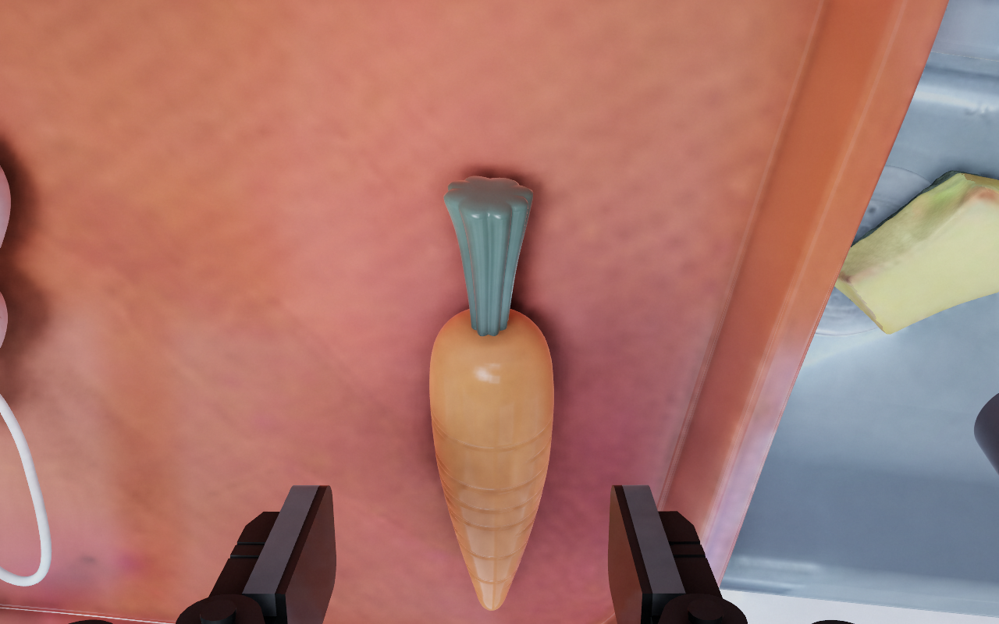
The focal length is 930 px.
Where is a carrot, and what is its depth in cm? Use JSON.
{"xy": [471, 434], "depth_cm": 21.2}
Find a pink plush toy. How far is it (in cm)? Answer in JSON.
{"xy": [30, 581], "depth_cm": 22.0}
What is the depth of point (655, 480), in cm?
25.8
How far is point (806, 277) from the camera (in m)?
0.206
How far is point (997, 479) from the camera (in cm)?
32.9
